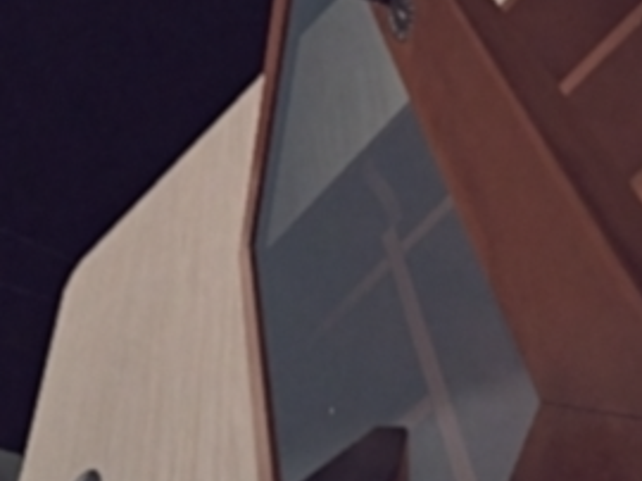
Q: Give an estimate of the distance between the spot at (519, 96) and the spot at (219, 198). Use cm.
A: 48.6
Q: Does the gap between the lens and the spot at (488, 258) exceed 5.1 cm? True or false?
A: True
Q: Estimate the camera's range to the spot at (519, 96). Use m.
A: 0.103
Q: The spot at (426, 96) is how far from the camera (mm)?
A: 136
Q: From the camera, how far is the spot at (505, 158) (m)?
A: 0.105
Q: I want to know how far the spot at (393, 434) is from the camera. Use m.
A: 0.100
